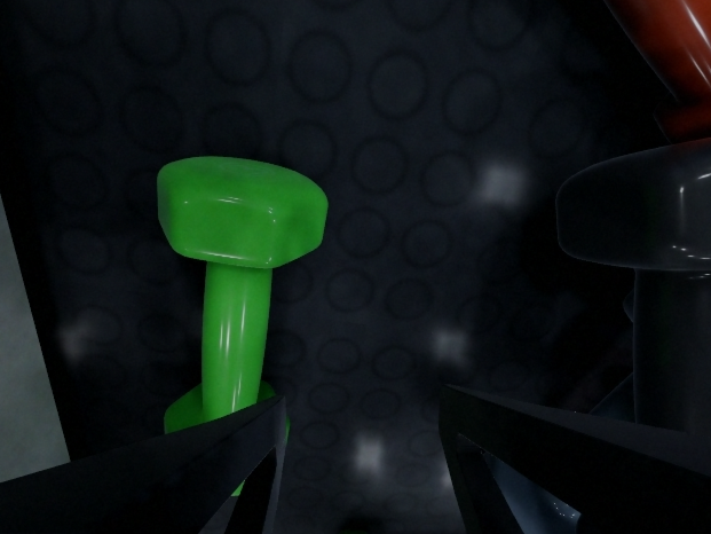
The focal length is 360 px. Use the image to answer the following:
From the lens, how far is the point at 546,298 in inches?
8.26

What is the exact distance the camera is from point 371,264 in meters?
0.191

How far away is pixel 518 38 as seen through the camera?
6.01 inches

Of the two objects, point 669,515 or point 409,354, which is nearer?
point 669,515

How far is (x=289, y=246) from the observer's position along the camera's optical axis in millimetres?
126

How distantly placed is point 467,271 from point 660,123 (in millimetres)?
102

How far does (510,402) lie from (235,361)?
0.403 ft

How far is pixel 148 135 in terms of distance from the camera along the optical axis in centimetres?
15.5

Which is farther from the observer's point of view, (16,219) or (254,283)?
(16,219)

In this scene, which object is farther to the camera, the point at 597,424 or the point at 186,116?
the point at 186,116

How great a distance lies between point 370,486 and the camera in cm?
27.0

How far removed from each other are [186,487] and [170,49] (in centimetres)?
16.3

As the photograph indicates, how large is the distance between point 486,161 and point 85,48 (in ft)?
0.583

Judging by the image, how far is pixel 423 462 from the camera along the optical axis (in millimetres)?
263

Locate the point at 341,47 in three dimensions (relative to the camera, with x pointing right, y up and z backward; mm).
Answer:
(-6, 90, -148)

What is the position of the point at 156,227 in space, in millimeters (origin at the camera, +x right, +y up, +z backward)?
(-99, 19, -173)

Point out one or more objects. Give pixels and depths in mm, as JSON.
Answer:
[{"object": "green dumbbell", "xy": [268, 221], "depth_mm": 116}]

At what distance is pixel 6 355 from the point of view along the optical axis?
0.373 ft
